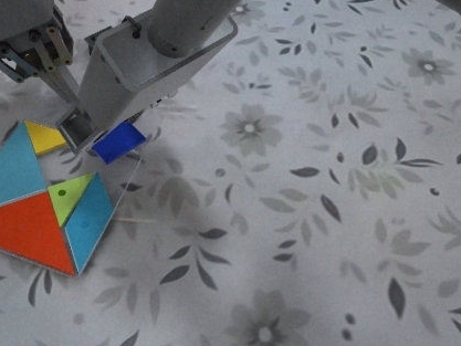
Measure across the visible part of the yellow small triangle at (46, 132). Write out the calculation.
Real size ≈ 2.8 cm
Edge pixels: (31, 138), (56, 129)
Size in pixels = √((56 - 31)² + (138 - 129)²) = 27 px
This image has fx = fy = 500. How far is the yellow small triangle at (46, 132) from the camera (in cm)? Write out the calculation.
Depth = focal length · real size / size in pixels = 500 · 2.8 / 27 = 51.9 cm
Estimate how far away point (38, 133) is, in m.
0.54
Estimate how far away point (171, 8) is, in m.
0.28
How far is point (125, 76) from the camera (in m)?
0.31
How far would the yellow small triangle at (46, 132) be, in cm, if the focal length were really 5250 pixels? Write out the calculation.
Depth = focal length · real size / size in pixels = 5250 · 2.8 / 27 = 544.4 cm
